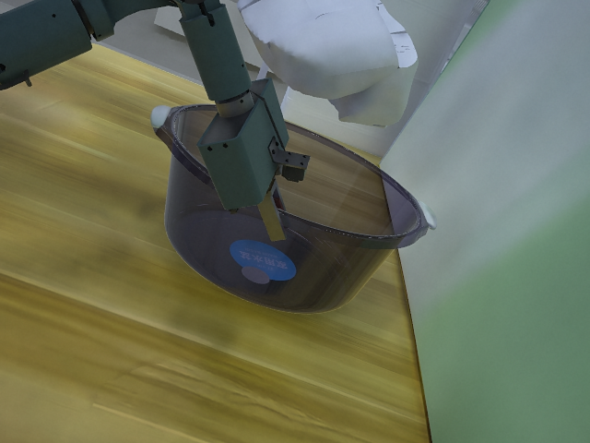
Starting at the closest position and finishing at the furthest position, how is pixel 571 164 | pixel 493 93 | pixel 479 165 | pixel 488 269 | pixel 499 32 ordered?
pixel 571 164, pixel 488 269, pixel 479 165, pixel 493 93, pixel 499 32

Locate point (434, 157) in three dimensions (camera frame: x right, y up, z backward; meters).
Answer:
(0.256, 0.118, -1.276)

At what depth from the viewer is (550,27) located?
1.081 meters

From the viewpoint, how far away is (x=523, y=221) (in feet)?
2.830

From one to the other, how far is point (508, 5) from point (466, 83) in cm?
16.5

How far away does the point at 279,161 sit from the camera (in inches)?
28.54

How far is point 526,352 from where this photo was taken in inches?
28.03

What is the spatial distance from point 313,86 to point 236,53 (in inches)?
8.23

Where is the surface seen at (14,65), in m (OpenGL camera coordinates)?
(-0.250, 0.139, -0.620)

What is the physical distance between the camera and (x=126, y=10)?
66.1 cm

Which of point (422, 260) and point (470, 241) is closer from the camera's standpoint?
point (470, 241)

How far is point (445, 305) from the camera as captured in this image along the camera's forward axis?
93.9cm

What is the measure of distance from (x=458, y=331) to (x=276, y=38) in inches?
16.80

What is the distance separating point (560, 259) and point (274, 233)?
30.9 cm

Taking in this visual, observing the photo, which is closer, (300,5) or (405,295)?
(300,5)

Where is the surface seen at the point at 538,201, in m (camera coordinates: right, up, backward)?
(0.299, 0.024, -0.853)

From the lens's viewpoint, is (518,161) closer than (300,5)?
No

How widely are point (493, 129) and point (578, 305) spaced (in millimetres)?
480

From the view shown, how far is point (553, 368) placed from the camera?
2.159 feet

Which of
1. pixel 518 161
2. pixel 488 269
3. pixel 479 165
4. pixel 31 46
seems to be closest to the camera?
pixel 31 46

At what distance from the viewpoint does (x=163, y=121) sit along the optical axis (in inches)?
34.69

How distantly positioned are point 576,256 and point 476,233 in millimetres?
251

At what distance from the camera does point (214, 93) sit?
26.95 inches
